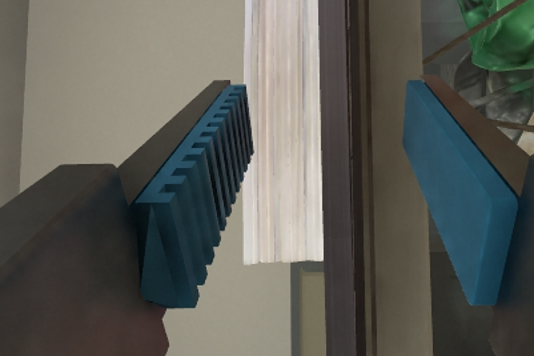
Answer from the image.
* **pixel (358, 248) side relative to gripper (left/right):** right
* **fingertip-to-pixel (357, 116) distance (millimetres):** 45
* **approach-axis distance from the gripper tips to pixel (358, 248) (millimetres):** 18
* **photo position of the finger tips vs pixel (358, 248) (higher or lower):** higher
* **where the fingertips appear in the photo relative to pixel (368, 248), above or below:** above
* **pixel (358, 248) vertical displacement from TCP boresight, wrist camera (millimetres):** 52 down
